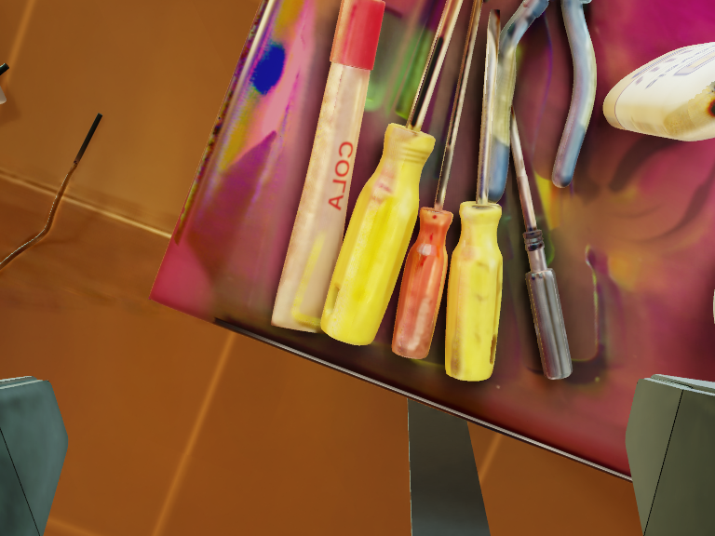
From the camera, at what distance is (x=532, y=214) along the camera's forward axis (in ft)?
1.751

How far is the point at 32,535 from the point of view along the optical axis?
0.120 meters

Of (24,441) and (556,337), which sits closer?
(24,441)

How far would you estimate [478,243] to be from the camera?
0.523m

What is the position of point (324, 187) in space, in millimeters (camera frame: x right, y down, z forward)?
(-17, -41, 527)

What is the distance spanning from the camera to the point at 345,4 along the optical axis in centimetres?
50.8

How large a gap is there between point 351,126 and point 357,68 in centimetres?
2.9

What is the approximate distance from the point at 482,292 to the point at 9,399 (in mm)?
424

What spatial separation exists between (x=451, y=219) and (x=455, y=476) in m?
0.319

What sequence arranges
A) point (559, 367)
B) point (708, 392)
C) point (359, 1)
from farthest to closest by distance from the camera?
point (559, 367) > point (359, 1) > point (708, 392)

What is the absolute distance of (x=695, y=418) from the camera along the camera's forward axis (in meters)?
0.101

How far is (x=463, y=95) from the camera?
524 mm

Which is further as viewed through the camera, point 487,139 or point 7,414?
point 487,139

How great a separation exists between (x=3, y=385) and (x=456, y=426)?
81.3 centimetres

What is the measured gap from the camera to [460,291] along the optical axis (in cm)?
52.7

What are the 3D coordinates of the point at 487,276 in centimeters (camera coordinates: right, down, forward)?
(6.6, 0.4, 52.3)

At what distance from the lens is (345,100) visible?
516 millimetres
